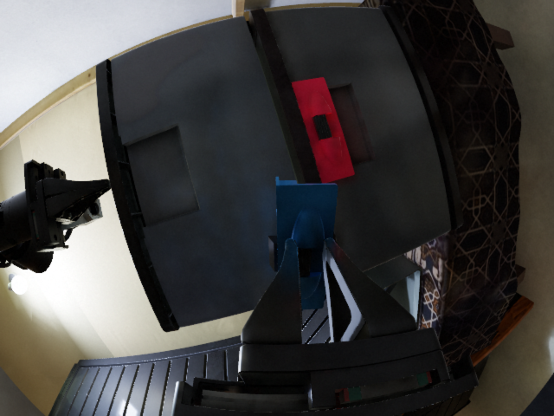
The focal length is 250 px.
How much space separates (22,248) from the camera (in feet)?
0.640

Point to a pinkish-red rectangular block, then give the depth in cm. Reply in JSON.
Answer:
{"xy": [310, 100], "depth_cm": 21.2}

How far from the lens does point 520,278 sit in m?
0.423

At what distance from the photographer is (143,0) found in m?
0.324

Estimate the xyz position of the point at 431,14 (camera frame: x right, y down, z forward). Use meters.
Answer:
(0.203, -0.254, 0.206)

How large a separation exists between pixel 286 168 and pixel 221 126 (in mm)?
70

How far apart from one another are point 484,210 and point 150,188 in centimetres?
42.8

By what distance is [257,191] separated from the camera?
214 millimetres

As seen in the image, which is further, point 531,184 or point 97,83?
point 531,184

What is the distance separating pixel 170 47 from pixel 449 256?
43.9 centimetres

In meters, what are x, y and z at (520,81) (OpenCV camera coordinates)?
(0.568, -0.294, 0.314)

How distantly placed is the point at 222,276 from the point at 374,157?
18.5 cm

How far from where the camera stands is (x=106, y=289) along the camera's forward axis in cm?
64.2

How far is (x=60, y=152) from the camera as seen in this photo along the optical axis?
20.94 inches

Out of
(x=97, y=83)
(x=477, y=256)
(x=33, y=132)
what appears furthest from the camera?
(x=33, y=132)

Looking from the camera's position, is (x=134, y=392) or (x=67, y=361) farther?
(x=67, y=361)

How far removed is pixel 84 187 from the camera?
20.2cm

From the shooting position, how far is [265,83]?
0.210 metres
